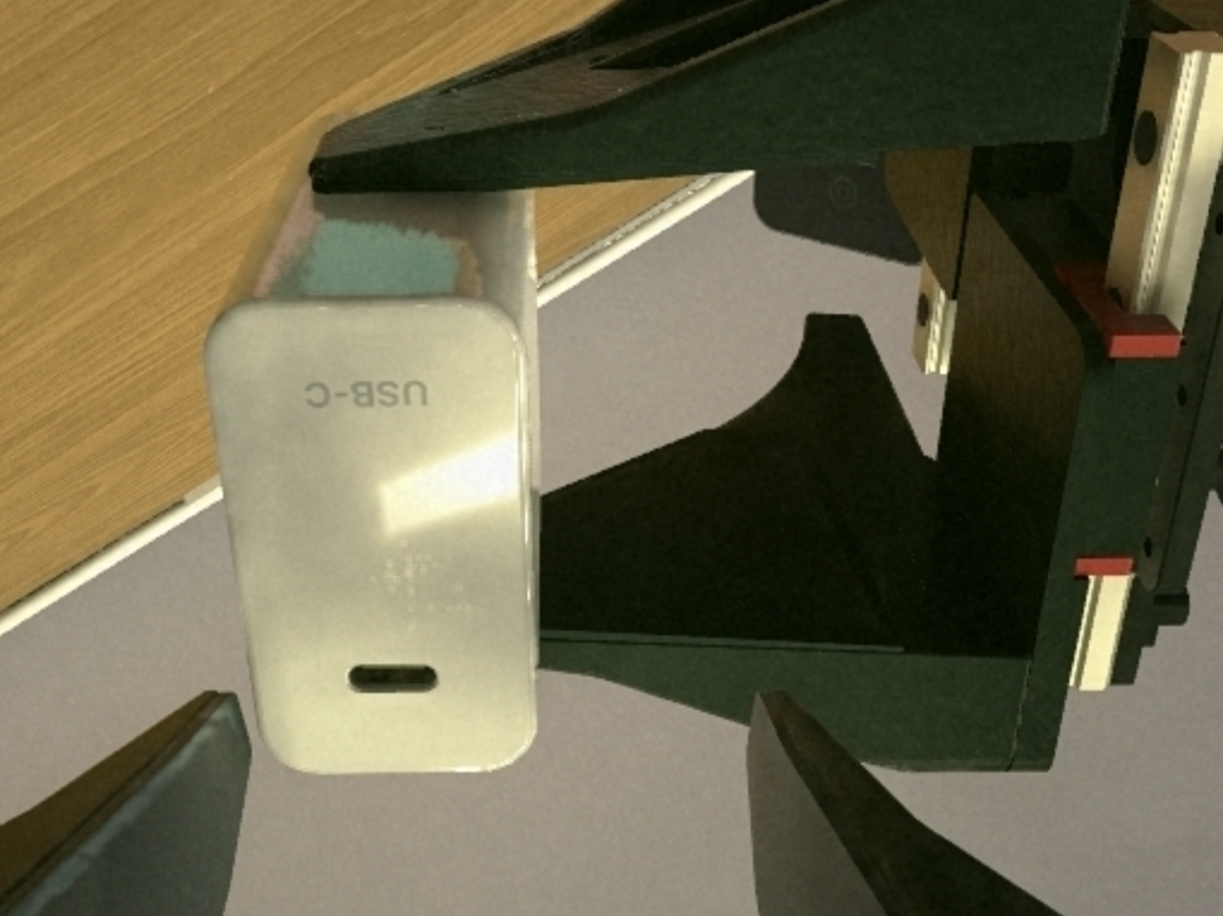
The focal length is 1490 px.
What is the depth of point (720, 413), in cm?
70.6
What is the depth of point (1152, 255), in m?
0.16
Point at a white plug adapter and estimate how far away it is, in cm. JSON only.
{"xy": [341, 528], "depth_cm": 13.6}
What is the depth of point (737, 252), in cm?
72.3
